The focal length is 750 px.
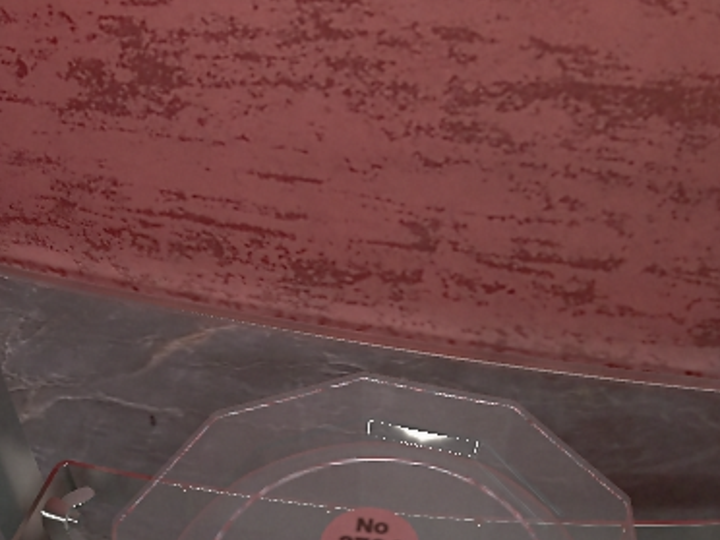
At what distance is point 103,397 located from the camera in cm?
31.1

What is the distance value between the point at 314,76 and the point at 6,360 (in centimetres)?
19.5

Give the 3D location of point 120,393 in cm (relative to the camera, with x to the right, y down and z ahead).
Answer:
(-10.4, 5.5, 31.4)

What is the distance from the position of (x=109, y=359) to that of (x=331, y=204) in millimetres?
126

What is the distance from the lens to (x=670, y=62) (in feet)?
0.88

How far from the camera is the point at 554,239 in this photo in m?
0.33

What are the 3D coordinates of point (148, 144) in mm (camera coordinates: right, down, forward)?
(-104, -61, 354)

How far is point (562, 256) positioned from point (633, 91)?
0.277 feet

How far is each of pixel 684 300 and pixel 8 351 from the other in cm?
32.0

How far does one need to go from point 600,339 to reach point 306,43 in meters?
0.20

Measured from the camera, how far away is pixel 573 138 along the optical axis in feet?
0.97

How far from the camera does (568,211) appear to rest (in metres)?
0.32

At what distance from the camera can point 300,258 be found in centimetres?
36.9

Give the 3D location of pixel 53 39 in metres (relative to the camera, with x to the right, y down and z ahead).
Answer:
(-0.150, -0.111, 0.334)

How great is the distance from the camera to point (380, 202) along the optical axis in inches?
13.35

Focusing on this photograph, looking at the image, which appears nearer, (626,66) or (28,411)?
(626,66)

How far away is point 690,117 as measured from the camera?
27.8cm

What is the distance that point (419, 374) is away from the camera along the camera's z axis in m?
0.33

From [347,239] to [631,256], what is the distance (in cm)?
13.2
